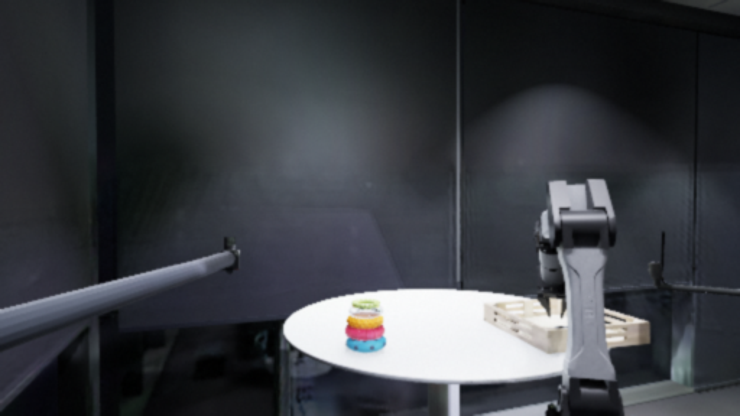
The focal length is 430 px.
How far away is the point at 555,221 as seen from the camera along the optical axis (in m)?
0.688

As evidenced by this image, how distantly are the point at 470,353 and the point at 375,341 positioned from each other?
0.724ft

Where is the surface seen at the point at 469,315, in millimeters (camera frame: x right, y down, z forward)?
(305, 332, 1322)

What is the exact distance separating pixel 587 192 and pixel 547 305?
0.406 m

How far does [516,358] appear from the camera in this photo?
0.945 m

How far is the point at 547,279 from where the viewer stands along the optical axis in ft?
3.347

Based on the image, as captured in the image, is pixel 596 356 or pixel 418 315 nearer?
pixel 596 356

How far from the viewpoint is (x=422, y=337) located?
3.638ft

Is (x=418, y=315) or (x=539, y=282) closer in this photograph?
(x=539, y=282)

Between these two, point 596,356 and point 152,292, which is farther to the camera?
point 596,356

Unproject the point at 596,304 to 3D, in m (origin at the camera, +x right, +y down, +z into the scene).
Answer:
(0.346, 0.147, 0.655)

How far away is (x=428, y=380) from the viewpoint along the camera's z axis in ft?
2.765

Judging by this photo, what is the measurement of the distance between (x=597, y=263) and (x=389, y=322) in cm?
70.2

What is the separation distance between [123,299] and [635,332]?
3.602ft

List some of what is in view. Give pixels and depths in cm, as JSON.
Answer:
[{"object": "blue ring", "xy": [373, 347], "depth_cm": 98.4}, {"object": "orange ring", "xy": [350, 321], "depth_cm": 100.5}]

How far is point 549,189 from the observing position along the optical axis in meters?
0.733

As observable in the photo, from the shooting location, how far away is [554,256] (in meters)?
0.962

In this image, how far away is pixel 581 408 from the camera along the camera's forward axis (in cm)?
63.2
